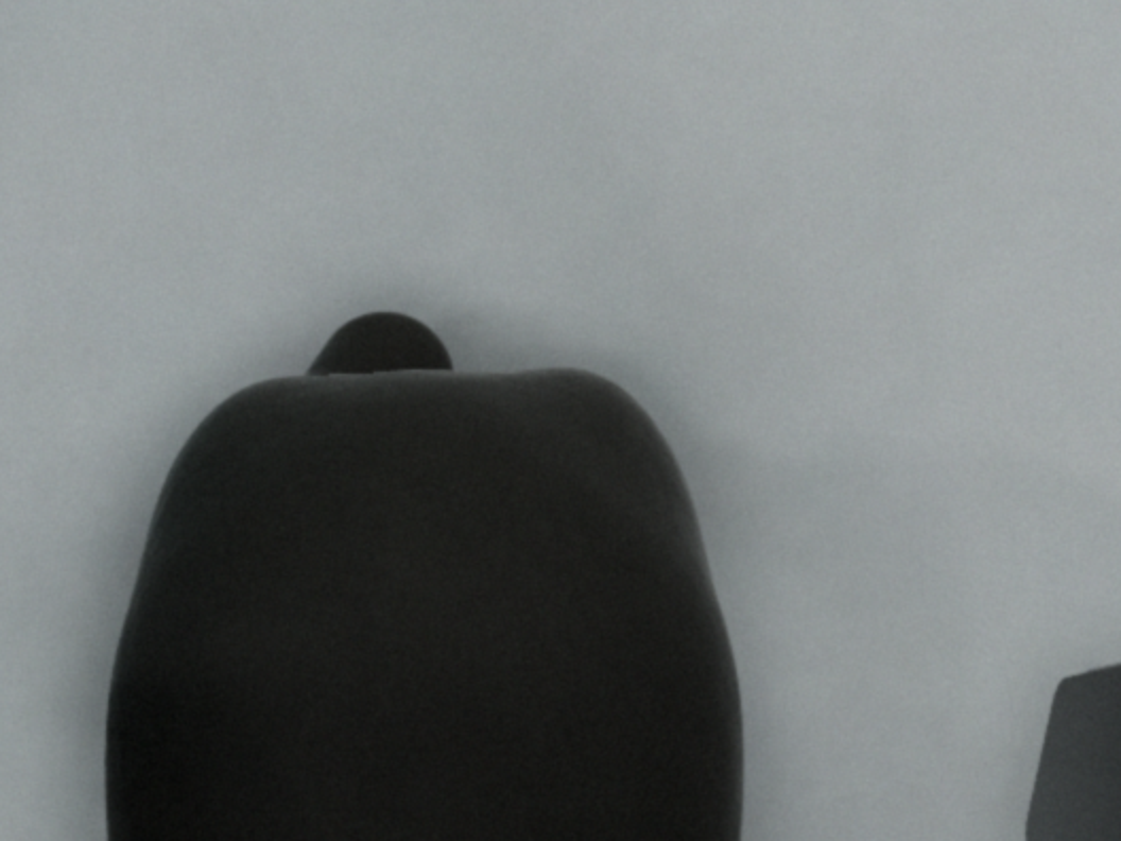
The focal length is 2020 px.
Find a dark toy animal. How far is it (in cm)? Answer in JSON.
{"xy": [366, 631], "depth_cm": 9.3}
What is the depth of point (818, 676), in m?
0.13
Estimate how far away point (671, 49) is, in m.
0.14
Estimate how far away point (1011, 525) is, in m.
0.14
